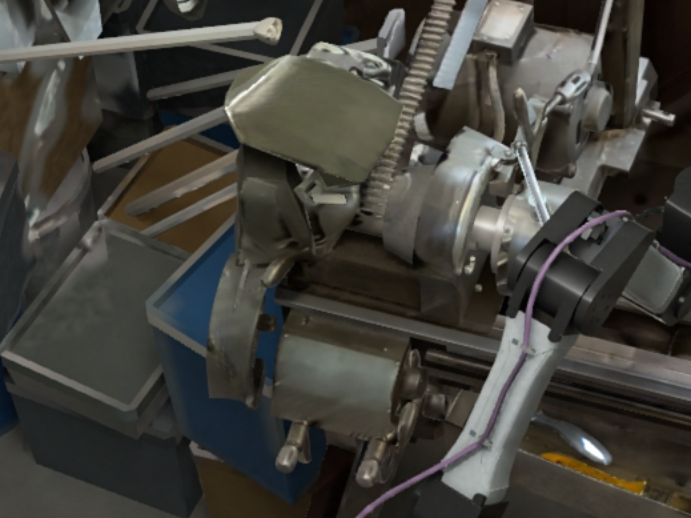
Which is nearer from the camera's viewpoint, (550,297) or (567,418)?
(550,297)

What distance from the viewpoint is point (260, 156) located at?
2.874 metres

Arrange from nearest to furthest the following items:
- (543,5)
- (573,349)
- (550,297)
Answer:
(550,297)
(573,349)
(543,5)

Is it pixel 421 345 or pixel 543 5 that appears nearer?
pixel 421 345

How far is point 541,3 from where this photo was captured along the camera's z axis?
4.321 metres

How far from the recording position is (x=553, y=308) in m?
2.504

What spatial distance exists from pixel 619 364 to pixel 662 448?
20.1 cm

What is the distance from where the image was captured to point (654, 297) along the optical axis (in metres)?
2.672

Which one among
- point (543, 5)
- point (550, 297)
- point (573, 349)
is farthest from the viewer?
point (543, 5)

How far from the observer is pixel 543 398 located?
292.7cm

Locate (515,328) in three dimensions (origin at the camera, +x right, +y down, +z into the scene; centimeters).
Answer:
(16.7, 6.8, 252.3)

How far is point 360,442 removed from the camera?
308.0 cm

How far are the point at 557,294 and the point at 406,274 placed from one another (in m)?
0.380

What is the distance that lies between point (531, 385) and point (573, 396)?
14.44 inches

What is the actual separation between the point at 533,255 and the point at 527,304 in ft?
0.163

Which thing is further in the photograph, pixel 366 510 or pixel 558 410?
pixel 558 410

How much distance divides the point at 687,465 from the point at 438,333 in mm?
345

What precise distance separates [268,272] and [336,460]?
1.087 feet

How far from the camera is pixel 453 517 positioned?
8.399 feet

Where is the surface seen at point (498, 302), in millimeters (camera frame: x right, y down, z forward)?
(172, 49, 2894)

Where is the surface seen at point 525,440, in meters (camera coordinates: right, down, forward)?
(0.210, 0.212, 3.017)

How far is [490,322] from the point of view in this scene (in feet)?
9.445

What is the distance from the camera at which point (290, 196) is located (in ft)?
9.342
